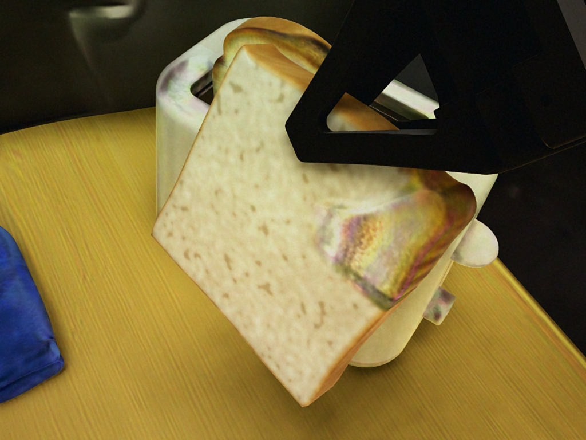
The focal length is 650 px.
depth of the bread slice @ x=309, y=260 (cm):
23.3
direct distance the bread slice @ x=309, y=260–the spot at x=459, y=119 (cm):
8.8
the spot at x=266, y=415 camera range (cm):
45.8
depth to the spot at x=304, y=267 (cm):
23.5
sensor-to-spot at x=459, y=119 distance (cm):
16.3
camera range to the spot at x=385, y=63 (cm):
21.9
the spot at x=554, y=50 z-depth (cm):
12.9
